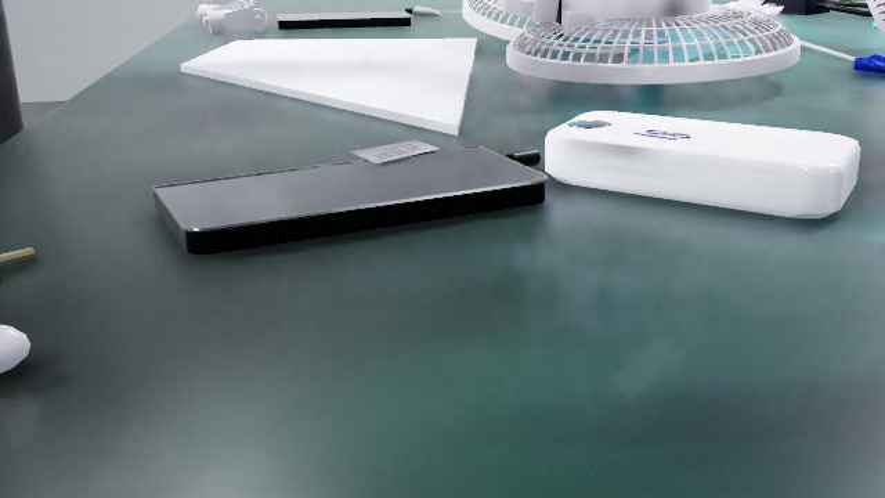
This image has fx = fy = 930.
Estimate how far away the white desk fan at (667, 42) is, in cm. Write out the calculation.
Physical size ≈ 20.6 cm
Endpoints: (510, 42), (800, 42)
Apparent size = 800 - 510 = 290 px
Depth = focal length × physical size / apparent size = 930 × 20.6 / 290 = 66.1 cm
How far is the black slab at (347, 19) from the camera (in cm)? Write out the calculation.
Physical size ≈ 16.1 cm
Endpoints: (276, 21), (410, 19)
Apparent size = √((410 - 276)² + (21 - 19)²) = 134 px
Depth = focal length × physical size / apparent size = 930 × 16.1 / 134 = 111.7 cm
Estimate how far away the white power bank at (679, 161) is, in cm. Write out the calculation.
Physical size ≈ 13.3 cm
Endpoints: (544, 148), (855, 179)
Apparent size = √((855 - 544)² + (179 - 148)²) = 313 px
Depth = focal length × physical size / apparent size = 930 × 13.3 / 313 = 39.5 cm
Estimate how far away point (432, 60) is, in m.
0.803
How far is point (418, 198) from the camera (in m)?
0.380
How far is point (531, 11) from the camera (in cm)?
67.9
